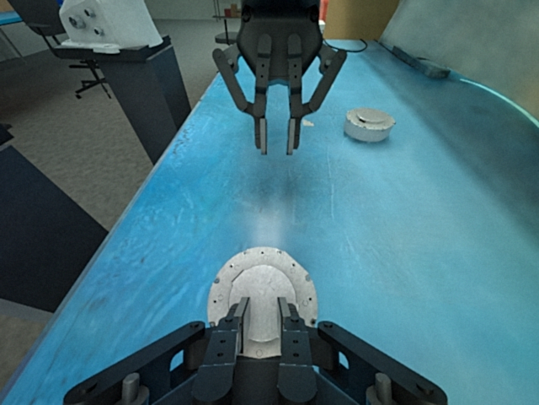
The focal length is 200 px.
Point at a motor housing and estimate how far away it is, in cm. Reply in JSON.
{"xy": [370, 120], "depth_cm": 39.6}
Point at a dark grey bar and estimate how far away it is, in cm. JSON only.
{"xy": [430, 72], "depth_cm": 67.7}
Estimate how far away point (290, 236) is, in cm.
27.1
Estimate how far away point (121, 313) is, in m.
0.21
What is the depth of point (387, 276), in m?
0.24
